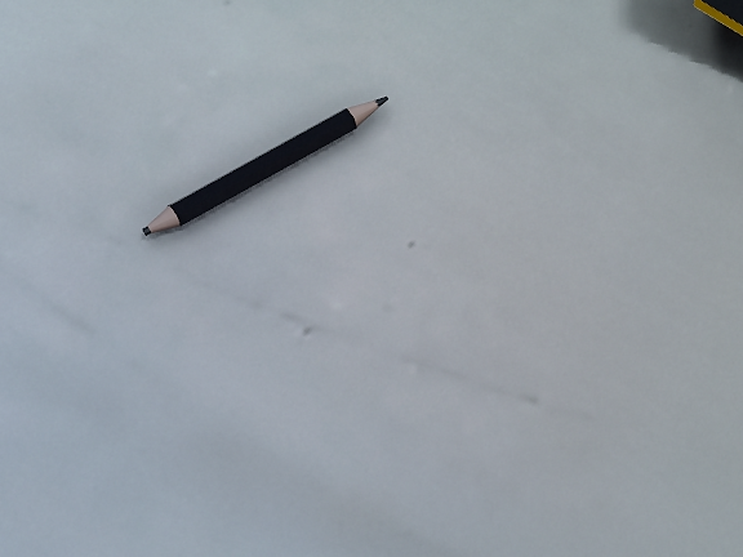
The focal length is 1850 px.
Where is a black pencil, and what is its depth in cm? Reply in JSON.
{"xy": [274, 159], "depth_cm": 52.0}
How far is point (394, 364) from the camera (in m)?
0.504
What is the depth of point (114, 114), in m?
0.529
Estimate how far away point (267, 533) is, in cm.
48.1
